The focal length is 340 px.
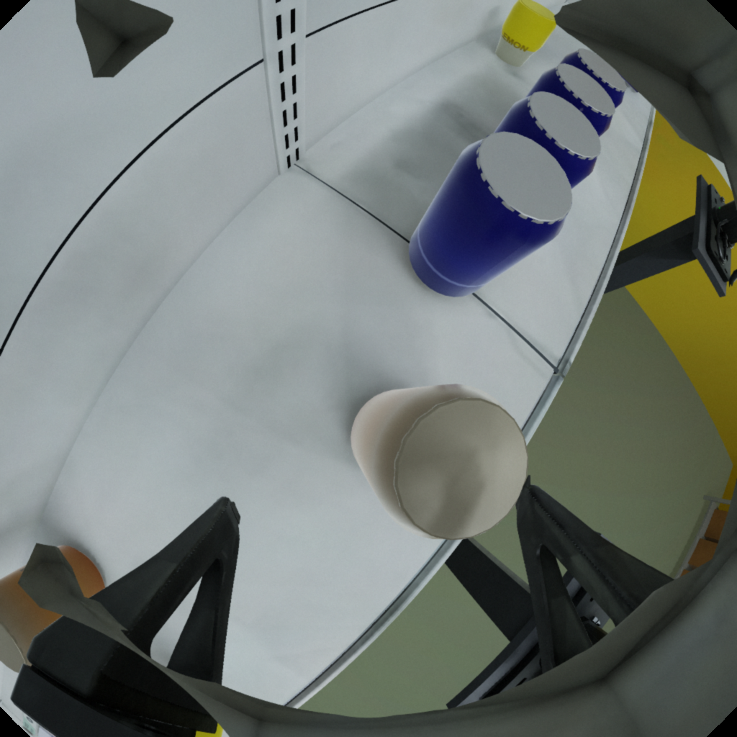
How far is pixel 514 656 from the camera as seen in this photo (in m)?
0.22

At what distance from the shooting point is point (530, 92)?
183 mm

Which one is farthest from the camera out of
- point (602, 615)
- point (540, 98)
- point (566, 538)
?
point (602, 615)

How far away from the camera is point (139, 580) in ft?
0.18

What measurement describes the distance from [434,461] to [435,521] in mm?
23

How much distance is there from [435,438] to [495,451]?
0.03 m

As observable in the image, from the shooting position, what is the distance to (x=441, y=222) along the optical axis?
0.568 feet

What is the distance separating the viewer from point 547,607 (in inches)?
2.90

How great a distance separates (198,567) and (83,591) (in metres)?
0.22

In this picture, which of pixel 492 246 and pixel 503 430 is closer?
pixel 503 430

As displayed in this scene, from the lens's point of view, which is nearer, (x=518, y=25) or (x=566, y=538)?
(x=566, y=538)

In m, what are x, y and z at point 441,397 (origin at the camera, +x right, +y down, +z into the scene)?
(0.027, 0.011, 0.124)

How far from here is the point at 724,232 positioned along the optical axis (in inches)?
11.43

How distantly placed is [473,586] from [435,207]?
1.370ft

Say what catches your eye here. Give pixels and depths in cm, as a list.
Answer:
- beige brown cylinder [478,464]: 11.8 cm
- yellow white container [518,32]: 23.5 cm

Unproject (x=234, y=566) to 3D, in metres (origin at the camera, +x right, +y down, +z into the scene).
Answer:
(-0.042, 0.063, 0.091)

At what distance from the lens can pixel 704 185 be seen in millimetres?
325

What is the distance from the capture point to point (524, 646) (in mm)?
218
